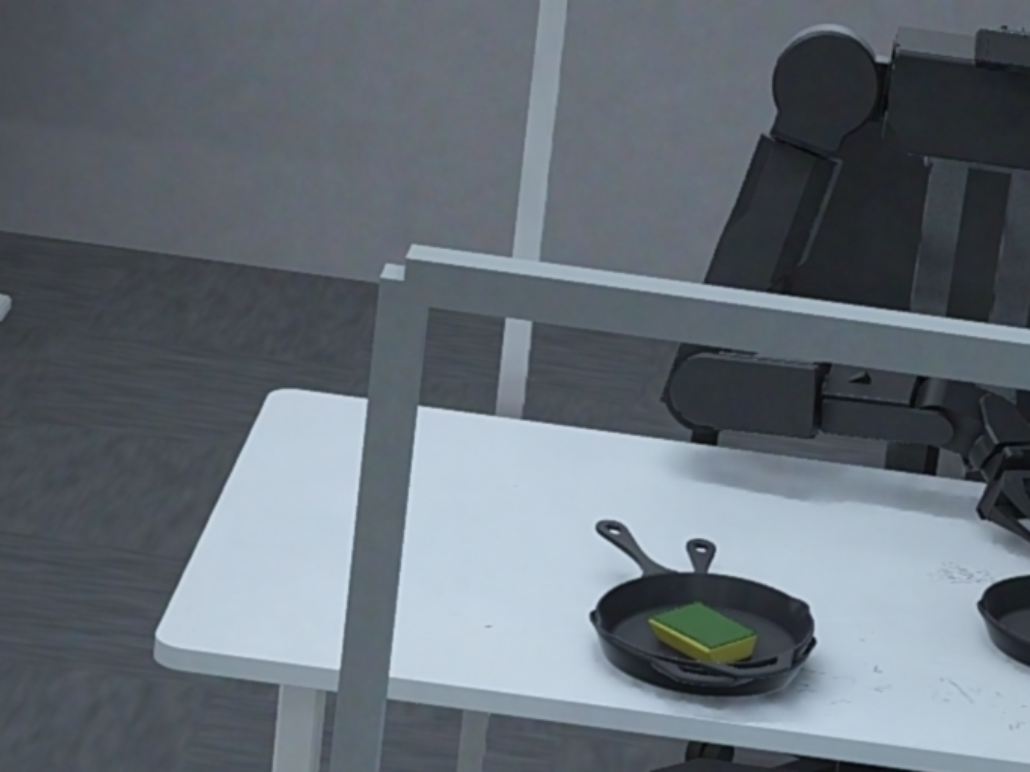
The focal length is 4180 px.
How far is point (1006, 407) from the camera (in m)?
4.68
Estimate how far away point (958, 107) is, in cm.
460.7
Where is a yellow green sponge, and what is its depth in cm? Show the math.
Pixel: (720, 632)
Edge pixels: (665, 612), (747, 657)
Apparent size = sqrt((747 - 665)^2 + (657 - 612)^2) = 94 px
Real size ≈ 9.9 cm
Distance from the camera = focal length * real size / apparent size = 4180 * 9.9 / 94 = 440.2 cm
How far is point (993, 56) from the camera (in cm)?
451.6
